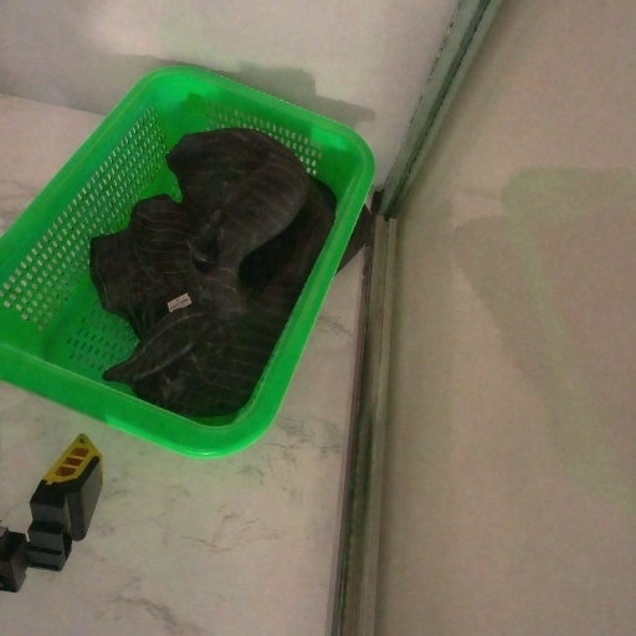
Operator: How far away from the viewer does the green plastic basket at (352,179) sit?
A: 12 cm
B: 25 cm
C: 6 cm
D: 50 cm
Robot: D
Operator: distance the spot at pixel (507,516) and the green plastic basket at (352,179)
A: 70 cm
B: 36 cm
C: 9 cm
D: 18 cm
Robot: B
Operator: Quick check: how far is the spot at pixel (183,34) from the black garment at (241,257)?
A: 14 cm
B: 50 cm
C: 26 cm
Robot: C
